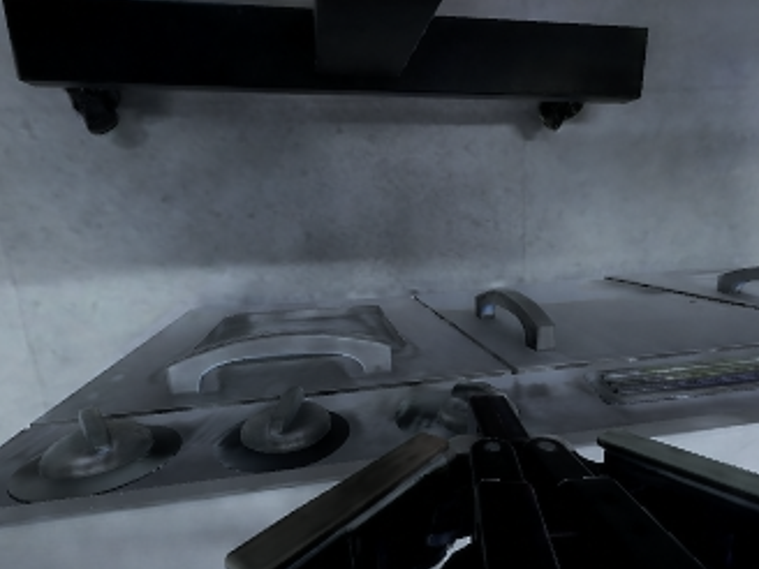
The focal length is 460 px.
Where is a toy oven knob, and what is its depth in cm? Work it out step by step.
Location: (264, 426)
Opposite edges: (255, 450), (316, 404)
Size in the image = sqrt((316 - 255)**2 + (450 - 404)**2) = 76 px
Actual size ~ 3.3 cm
Depth = focal length * actual size / size in the image = 460 * 3.3 / 76 = 20.0 cm
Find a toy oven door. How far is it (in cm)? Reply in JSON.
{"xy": [179, 368], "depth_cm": 24.9}
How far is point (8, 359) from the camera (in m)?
0.53
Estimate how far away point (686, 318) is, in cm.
35.7
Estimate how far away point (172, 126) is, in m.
0.50
